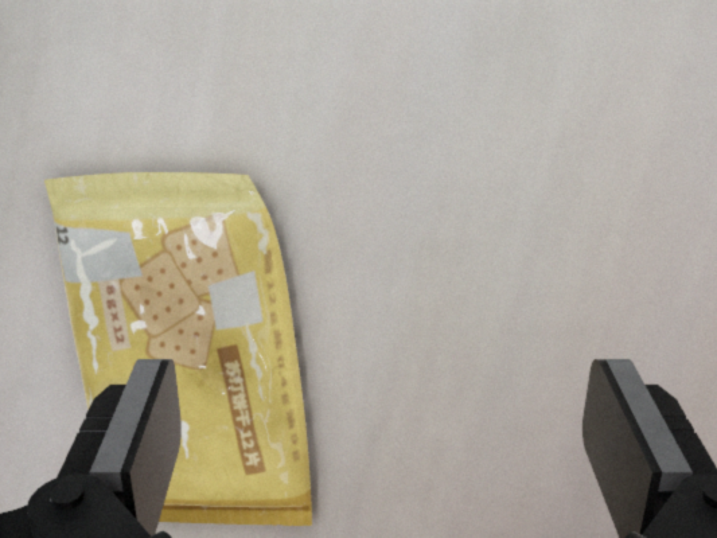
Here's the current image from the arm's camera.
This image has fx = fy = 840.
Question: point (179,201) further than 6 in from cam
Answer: yep

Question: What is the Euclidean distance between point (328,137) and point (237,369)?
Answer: It comes to 4.0 in.

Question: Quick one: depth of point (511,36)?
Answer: Roughly 12.8 in.

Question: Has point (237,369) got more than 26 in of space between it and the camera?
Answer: nope

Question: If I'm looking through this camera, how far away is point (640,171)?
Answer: 13.1 in.

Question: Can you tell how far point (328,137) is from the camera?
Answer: That's 13.3 in.

